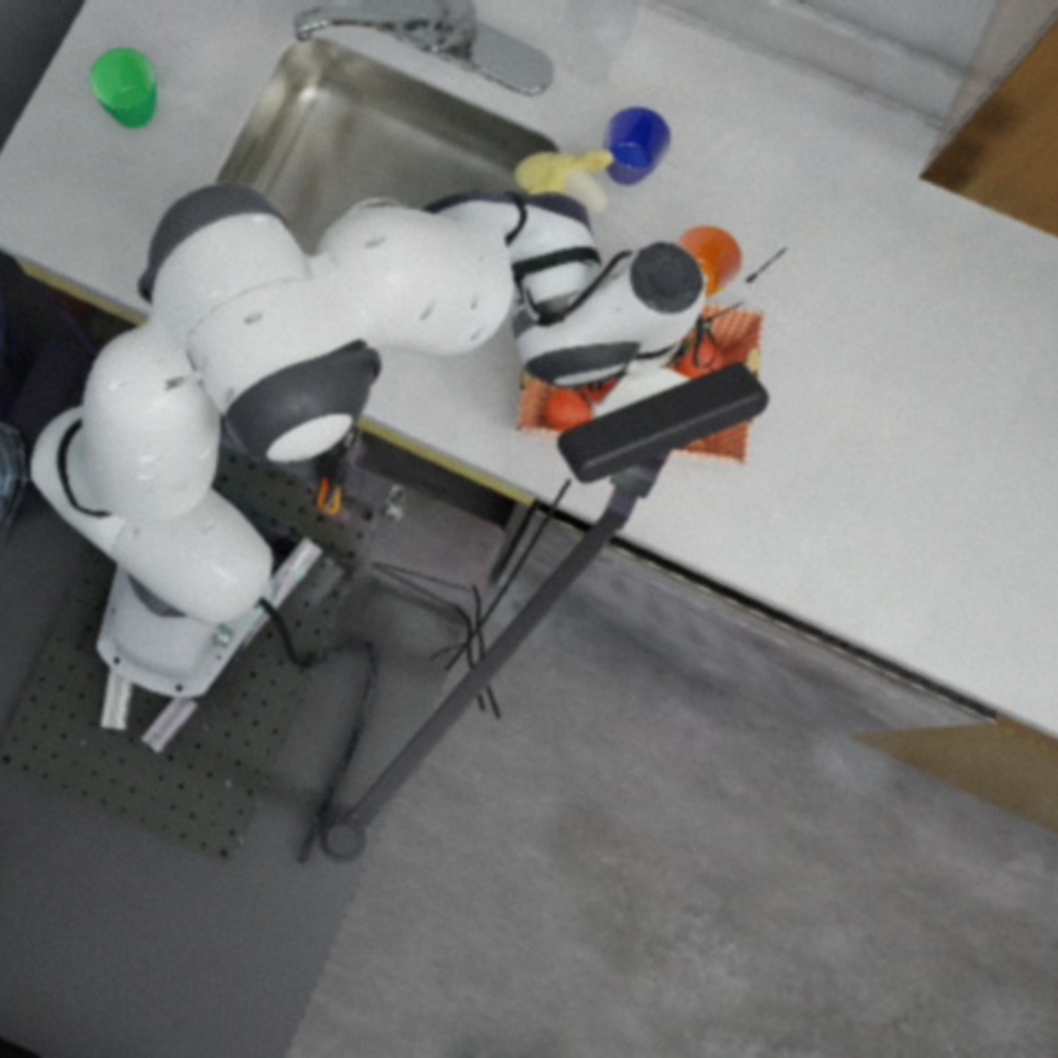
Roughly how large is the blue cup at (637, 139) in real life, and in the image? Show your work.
True size ≈ 8.6 cm
Edge pixels: (637, 108), (637, 182)
Size in pixels = 182 − 108 = 74 px
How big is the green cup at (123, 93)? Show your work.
True size ≈ 8.9 cm
Edge pixels: (123, 48), (123, 125)
Size in pixels = 125 − 48 = 77 px
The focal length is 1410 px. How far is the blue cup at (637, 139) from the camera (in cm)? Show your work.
Depth = focal length × true size ÷ size in pixels = 1410 × 8.6 ÷ 74 = 163.9 cm
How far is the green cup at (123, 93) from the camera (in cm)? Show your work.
Depth = focal length × true size ÷ size in pixels = 1410 × 8.9 ÷ 77 = 163.0 cm
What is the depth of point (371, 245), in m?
1.026
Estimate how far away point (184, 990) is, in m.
1.635
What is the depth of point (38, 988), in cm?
163.8
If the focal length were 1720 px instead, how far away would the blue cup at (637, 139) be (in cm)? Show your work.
Depth = focal length × true size ÷ size in pixels = 1720 × 8.6 ÷ 74 = 199.9 cm
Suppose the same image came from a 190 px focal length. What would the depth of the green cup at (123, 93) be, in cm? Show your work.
Depth = focal length × true size ÷ size in pixels = 190 × 8.9 ÷ 77 = 22.0 cm
